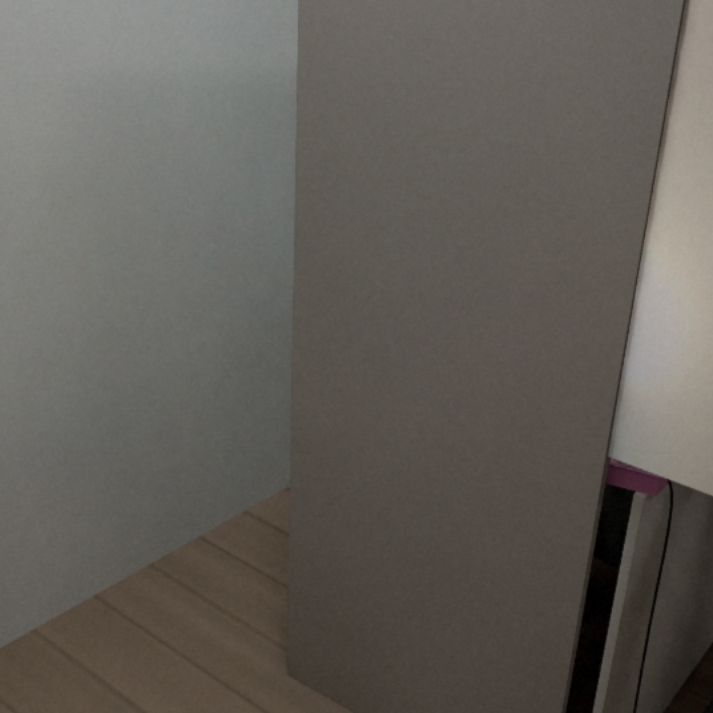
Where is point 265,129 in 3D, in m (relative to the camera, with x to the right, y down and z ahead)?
(-0.212, -0.530, 2.246)

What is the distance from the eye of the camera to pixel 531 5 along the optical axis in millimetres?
1271

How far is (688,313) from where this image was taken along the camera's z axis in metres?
1.271

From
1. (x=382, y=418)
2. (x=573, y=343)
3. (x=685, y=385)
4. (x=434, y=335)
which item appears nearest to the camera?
(x=685, y=385)

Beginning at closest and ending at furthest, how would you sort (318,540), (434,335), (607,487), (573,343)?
(573,343), (434,335), (318,540), (607,487)

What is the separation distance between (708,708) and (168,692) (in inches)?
41.90

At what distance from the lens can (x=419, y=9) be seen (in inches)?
54.08

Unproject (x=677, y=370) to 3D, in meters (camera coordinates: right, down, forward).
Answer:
(0.446, 0.019, 1.305)

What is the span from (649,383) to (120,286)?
1.179 metres

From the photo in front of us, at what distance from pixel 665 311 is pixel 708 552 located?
0.783 metres

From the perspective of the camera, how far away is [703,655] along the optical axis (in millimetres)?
2130

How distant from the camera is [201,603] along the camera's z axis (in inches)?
88.72

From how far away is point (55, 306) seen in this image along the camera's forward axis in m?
1.946

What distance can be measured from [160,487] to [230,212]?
681 mm

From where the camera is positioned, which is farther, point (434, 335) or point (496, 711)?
point (496, 711)

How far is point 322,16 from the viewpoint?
1.478 metres

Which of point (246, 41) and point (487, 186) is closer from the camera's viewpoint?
point (487, 186)

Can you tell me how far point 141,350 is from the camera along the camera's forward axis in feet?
7.072

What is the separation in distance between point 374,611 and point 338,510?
8.29 inches

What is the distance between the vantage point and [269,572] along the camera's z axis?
236.7 centimetres

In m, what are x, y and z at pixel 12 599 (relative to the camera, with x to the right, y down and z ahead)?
(-0.732, 0.518, 2.085)

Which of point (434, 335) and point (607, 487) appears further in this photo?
point (607, 487)

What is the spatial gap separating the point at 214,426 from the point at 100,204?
2.250 ft
